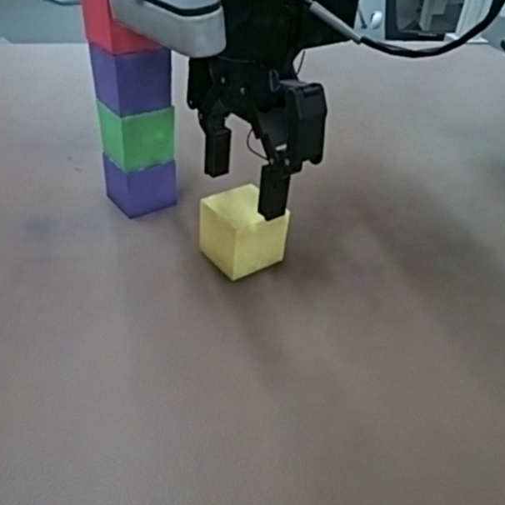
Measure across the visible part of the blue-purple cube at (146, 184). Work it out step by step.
True size: about 8.3 cm
Endpoints: (105, 186), (176, 183)
Size in the image = sqrt((176 - 105)^2 + (186 - 183)^2) = 71 px
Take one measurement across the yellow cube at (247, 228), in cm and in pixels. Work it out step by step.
True size: about 9.4 cm
Endpoints: (200, 245), (288, 215)
Size in the image = sqrt((288 - 200)^2 + (245 - 215)^2) = 93 px
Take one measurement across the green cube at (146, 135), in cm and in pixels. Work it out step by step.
True size: about 8.0 cm
Endpoints: (100, 134), (174, 136)
Size in the image = sqrt((174 - 100)^2 + (136 - 134)^2) = 74 px
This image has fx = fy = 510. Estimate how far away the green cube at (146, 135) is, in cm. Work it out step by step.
Distance from the camera = focal length * true size / size in the image = 510 * 8.0 / 74 = 55.1 cm
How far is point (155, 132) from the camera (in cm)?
51.6
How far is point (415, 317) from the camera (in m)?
0.442
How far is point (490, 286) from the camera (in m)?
0.478
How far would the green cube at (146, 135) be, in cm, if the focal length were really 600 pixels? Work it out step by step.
Distance from the camera = focal length * true size / size in the image = 600 * 8.0 / 74 = 64.9 cm
